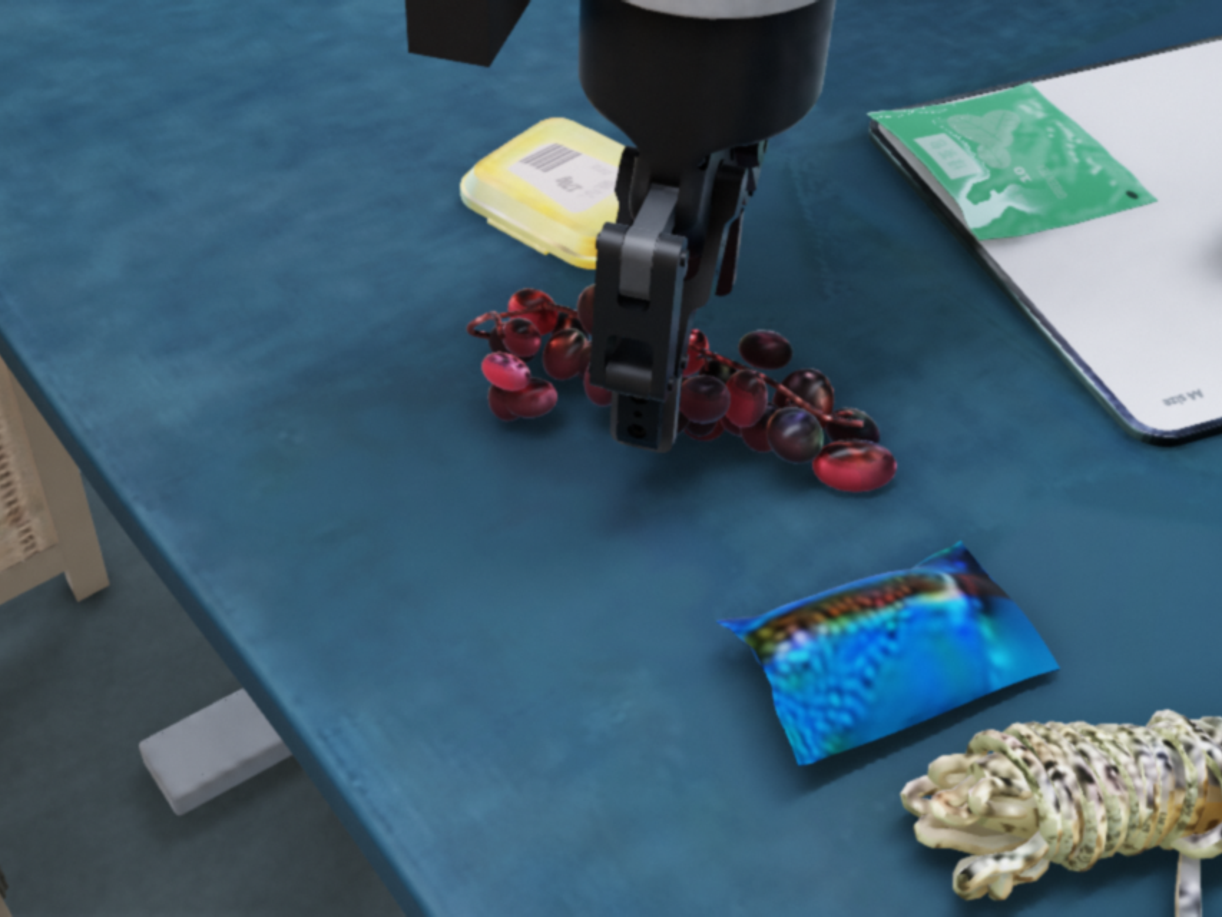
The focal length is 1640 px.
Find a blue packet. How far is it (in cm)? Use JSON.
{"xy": [880, 635], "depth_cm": 50.7}
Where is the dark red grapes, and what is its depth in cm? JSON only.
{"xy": [719, 393], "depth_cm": 56.4}
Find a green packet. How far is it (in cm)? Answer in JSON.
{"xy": [982, 145], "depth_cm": 70.9}
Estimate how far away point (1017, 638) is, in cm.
52.5
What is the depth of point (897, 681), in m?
0.505
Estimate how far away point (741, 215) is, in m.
0.590
